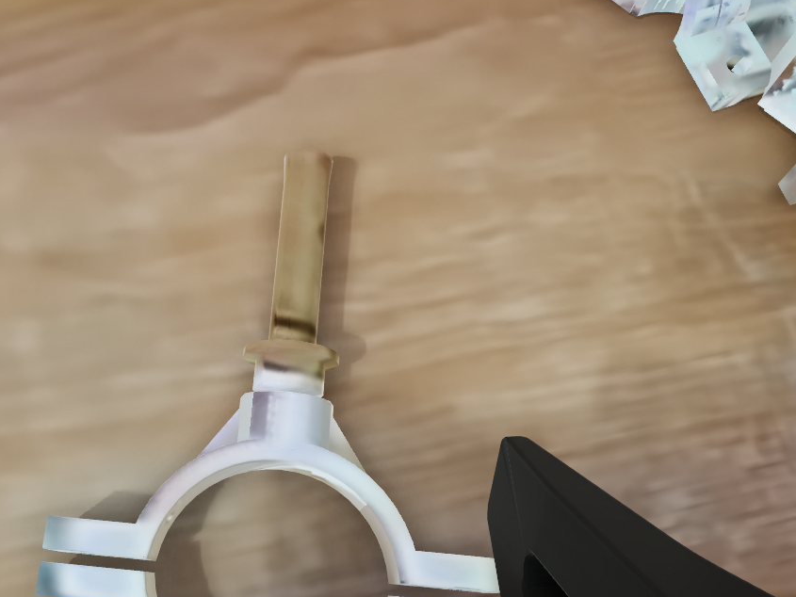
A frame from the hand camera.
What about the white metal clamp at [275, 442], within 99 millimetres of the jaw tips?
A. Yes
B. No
A
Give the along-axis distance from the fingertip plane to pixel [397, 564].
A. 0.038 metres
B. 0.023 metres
A
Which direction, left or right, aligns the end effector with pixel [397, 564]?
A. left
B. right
B
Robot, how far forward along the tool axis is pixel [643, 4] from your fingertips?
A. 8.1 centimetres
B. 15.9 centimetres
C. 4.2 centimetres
B
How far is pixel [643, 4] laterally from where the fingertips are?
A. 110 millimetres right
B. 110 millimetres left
A
